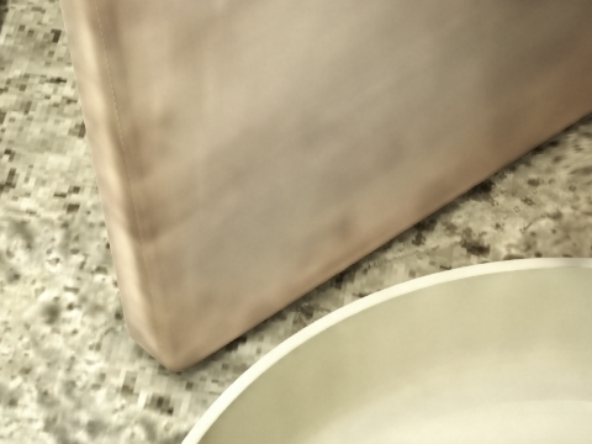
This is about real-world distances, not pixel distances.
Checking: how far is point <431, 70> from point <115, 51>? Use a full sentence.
The distance from point <431, 70> to point <115, 51> is 14.3 centimetres.
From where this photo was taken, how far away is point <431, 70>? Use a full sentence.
The camera is separated from point <431, 70> by 66.9 centimetres.
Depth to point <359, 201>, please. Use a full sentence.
The distance between the lens and point <359, 201> is 67.7 centimetres.
